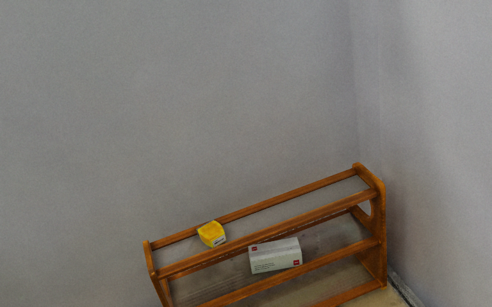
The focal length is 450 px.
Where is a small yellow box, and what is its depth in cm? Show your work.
Position in the image: (207, 232)
Endpoints: (201, 240), (222, 228)
Span in the image = sqrt((222 - 201)^2 + (240 - 228)^2) = 24 px
Real span: about 4.8 cm
Depth = focal length * real span / span in the image = 450 * 4.8 / 24 = 90.0 cm
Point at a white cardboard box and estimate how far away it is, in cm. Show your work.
Position in the image: (282, 254)
Endpoints: (249, 259), (300, 250)
Span in the image = sqrt((300 - 249)^2 + (259 - 250)^2) = 52 px
Real span: about 11.2 cm
Depth = focal length * real span / span in the image = 450 * 11.2 / 52 = 96.9 cm
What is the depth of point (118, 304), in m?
1.091
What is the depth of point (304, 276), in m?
1.126
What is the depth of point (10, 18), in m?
0.741
